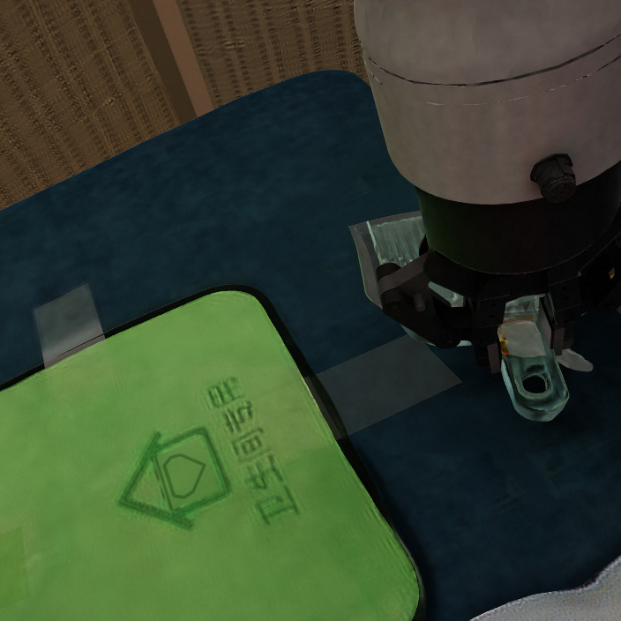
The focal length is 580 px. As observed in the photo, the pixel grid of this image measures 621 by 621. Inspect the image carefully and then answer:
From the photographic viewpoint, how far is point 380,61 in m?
0.172

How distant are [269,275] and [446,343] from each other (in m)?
0.193

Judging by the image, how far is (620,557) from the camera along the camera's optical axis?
28.9cm

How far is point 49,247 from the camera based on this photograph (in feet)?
1.773

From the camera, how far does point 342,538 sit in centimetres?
32.2

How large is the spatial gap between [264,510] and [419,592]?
100mm

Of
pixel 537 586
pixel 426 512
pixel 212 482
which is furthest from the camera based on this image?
pixel 212 482

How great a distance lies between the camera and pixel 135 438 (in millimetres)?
388

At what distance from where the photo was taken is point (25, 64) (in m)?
0.777

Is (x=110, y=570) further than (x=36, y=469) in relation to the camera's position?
No

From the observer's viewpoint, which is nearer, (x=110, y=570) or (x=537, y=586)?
(x=537, y=586)

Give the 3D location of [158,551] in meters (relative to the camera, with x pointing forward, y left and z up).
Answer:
(0.334, 0.093, -0.147)

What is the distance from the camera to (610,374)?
1.185 feet

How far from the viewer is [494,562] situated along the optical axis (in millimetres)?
306

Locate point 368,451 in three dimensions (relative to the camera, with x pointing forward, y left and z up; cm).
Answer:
(35.7, -3.6, -8.8)

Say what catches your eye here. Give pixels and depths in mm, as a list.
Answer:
- green cloth [82, 562]: 338 mm

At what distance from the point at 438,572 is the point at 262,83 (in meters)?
0.810

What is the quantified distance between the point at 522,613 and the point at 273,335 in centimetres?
23.4
